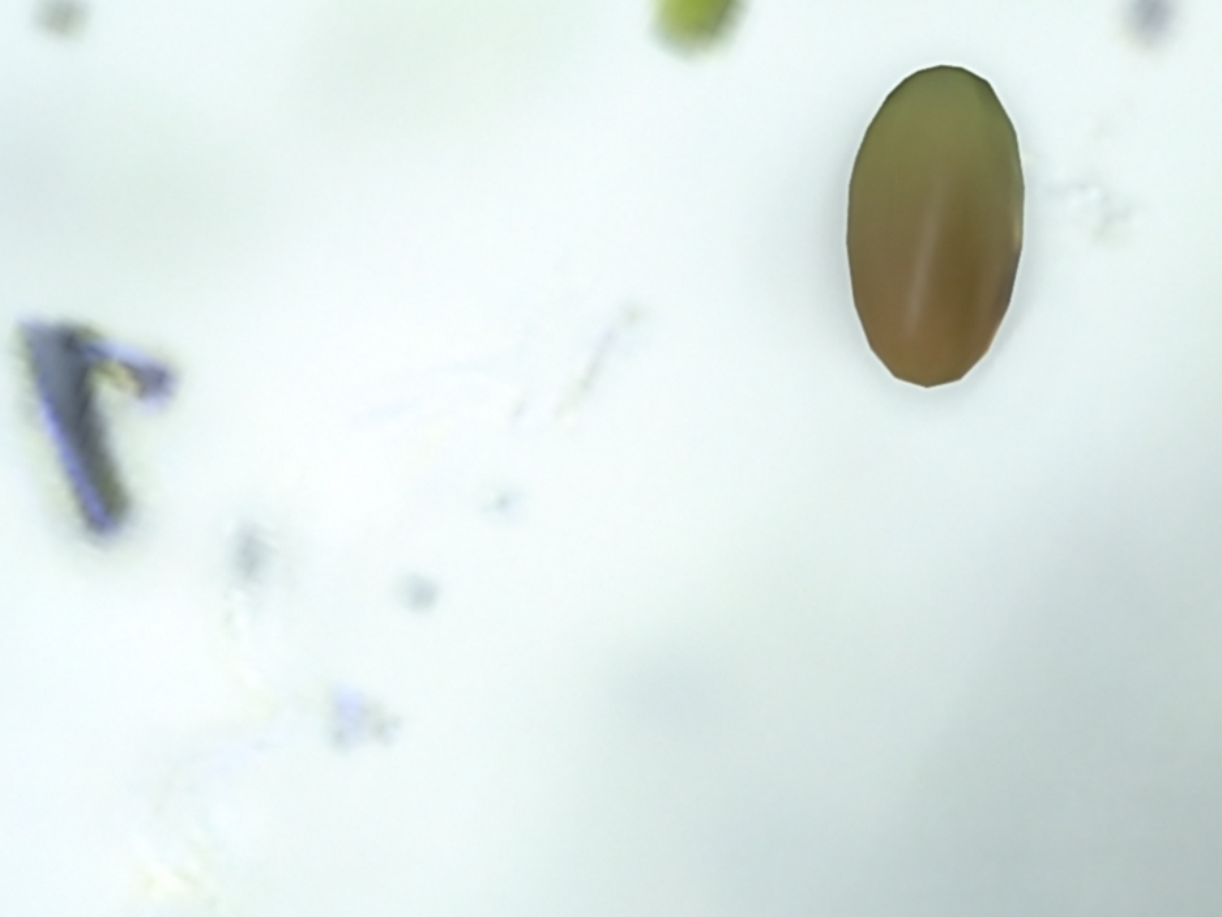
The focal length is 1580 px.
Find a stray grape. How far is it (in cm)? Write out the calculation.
Position in the image: (961, 148)
Opposite edges: (929, 387), (940, 65)
Size in pixels = √((940 − 929)² + (387 − 65)²) = 322 px
Physical size ≈ 2.7 cm
Depth = focal length × physical size ÷ size in pixels = 1580 × 2.7 ÷ 322 = 13.2 cm
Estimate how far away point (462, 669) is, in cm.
15.0
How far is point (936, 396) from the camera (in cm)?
14.0
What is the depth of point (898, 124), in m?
0.130
